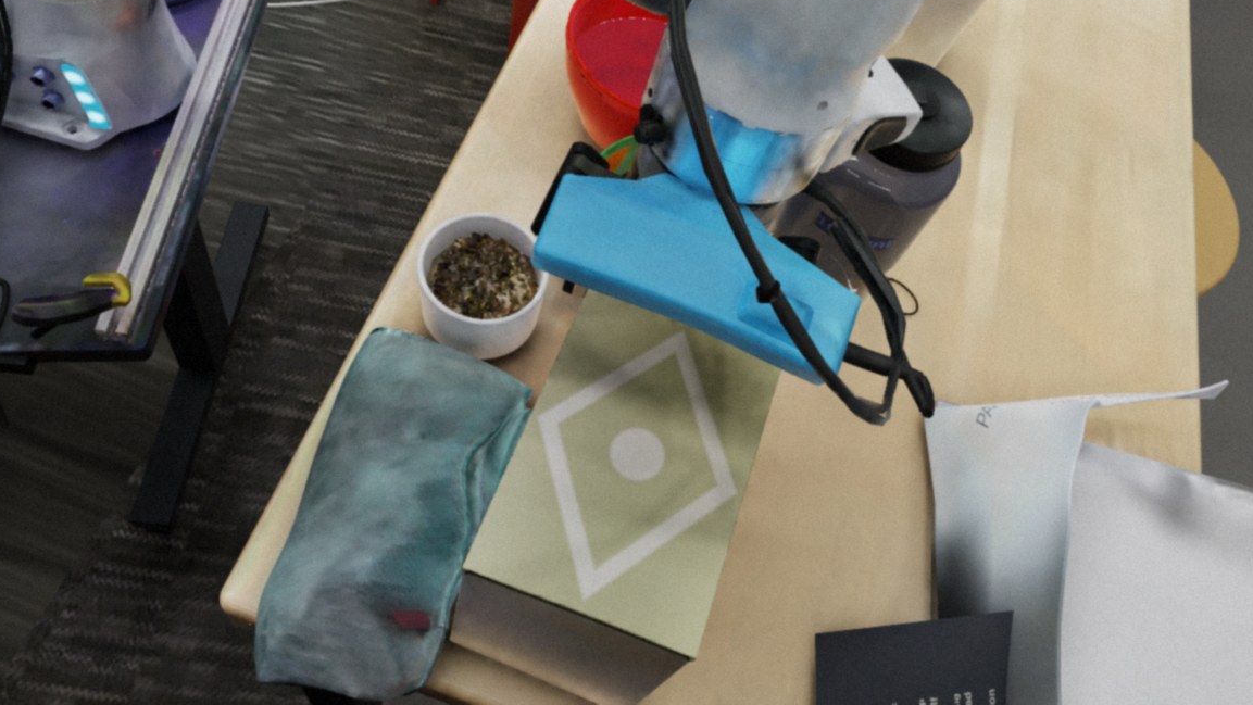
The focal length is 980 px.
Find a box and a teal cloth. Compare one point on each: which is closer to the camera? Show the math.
Box: at (633, 491), depth ~ 45.1 cm
Teal cloth: at (398, 584), depth ~ 52.7 cm
Compare the depths: 45.1 < 52.7
Closer to the camera: box
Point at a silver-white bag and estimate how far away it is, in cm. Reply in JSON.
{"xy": [1023, 476], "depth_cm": 59.4}
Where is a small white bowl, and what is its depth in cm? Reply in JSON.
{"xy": [521, 327], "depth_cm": 61.5}
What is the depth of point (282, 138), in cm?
185.1
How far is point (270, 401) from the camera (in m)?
1.60
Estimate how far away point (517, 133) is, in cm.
73.9
